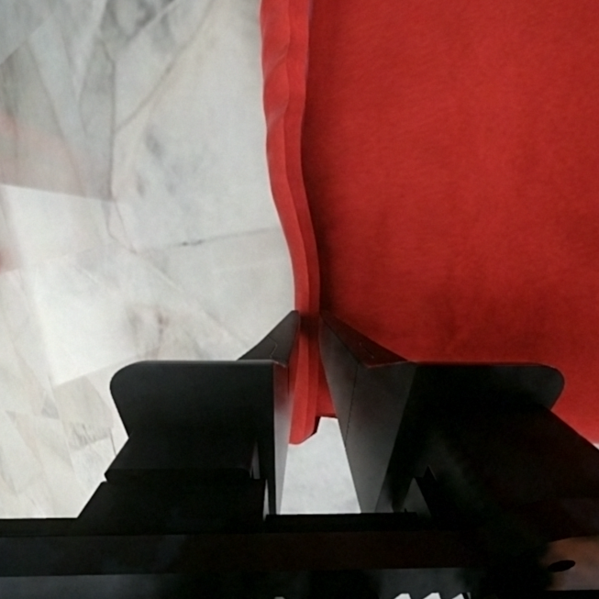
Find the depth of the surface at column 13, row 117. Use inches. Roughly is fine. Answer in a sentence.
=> From the lens, the surface at column 13, row 117 is about 12 inches away.
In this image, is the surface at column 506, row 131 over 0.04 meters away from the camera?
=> Yep
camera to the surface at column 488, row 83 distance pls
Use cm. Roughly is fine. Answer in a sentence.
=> From the viewpoint of this photo, the surface at column 488, row 83 is 7 centimeters away.
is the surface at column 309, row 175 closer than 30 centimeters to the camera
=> Yep
